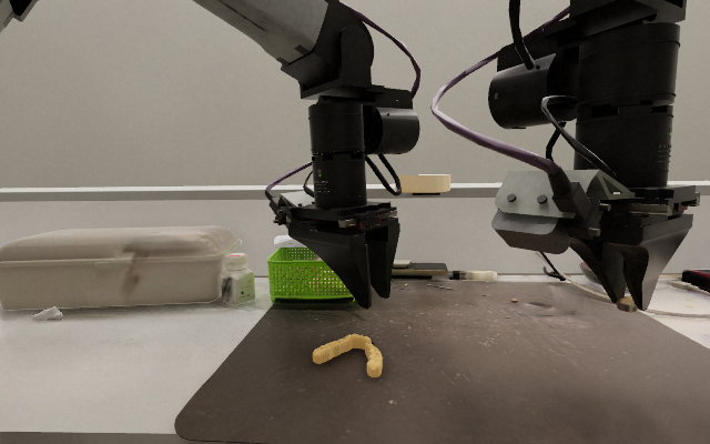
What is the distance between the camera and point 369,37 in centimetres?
36.2

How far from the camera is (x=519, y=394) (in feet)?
1.002

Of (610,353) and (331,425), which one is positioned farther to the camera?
(610,353)

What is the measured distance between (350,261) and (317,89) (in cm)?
17.8

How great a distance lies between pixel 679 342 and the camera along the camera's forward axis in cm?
39.3

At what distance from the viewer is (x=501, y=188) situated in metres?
0.250

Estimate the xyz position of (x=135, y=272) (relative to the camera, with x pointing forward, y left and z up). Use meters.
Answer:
(0.517, 0.309, -0.071)

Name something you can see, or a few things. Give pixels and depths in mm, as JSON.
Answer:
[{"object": "small white bottle", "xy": [233, 283], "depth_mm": 518}, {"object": "thick beige slab", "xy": [424, 185], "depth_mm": 509}, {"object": "yellow dental arch model", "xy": [373, 366], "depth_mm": 333}, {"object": "plastic container", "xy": [83, 268], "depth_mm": 510}]

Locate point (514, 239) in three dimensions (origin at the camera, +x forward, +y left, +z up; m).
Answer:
(0.235, -0.102, -0.011)

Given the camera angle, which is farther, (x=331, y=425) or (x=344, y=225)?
(x=344, y=225)

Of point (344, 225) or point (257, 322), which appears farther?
point (257, 322)

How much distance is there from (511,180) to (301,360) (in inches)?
10.20

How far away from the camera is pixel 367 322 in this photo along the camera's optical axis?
17.94 inches

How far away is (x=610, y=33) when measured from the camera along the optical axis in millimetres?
243

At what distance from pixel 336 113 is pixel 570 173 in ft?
0.708

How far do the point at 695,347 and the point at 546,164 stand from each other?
1.171ft

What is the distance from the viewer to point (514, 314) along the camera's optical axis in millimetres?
474

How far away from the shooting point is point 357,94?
1.299 feet
